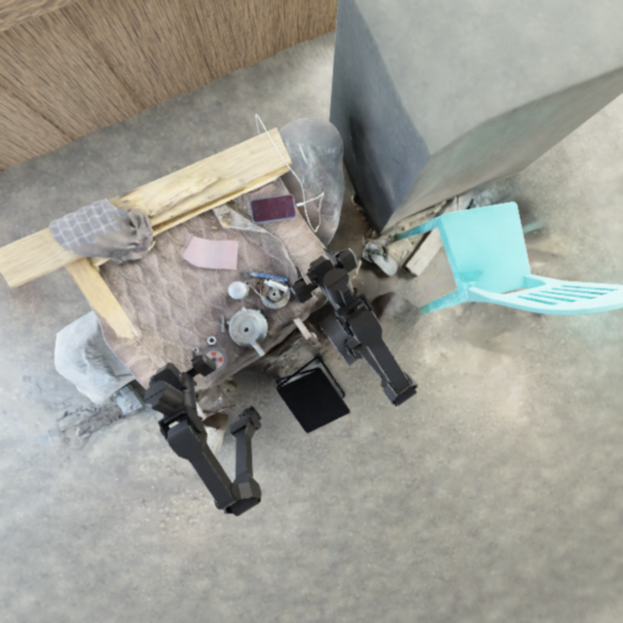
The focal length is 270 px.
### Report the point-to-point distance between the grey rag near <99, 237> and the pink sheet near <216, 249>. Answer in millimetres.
Roughly 348 millimetres in a straight line.

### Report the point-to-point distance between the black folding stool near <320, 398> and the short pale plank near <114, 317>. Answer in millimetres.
Roughly 897 millimetres in a straight line.

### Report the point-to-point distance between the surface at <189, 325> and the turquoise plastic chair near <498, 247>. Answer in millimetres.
Roughly 1244 millimetres in a straight line.

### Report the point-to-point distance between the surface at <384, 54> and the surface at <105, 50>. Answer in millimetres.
Roughly 1140 millimetres in a straight line.

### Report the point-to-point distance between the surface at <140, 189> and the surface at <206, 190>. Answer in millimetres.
Roughly 206 millimetres in a straight line.

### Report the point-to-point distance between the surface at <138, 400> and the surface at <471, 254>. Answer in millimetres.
Roughly 1722 millimetres in a straight line.

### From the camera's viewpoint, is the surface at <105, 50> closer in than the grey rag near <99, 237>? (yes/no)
No

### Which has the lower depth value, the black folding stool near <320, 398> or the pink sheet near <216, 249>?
The pink sheet sits closer.

